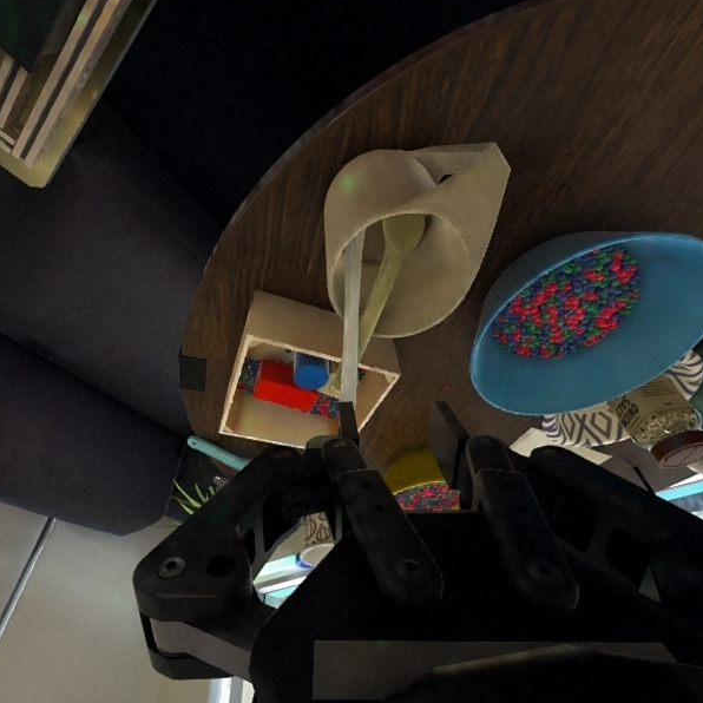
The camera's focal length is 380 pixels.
true distance the spoon at [412, 225] to the thin whitish utensil at [350, 350] = 0.116 m
point [551, 107]/point [190, 651] closer to camera = point [190, 651]
lens-to-thin whitish utensil at [350, 350] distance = 0.206 m
farther from lens, the spoon at [412, 225] or the blue bowl at [669, 303] = the blue bowl
point [558, 296] vs point [622, 486] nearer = point [622, 486]
camera range to point [690, 137] = 0.277 m
range to point [263, 383] = 0.345 m
point [104, 339] depth estimate = 1.115 m
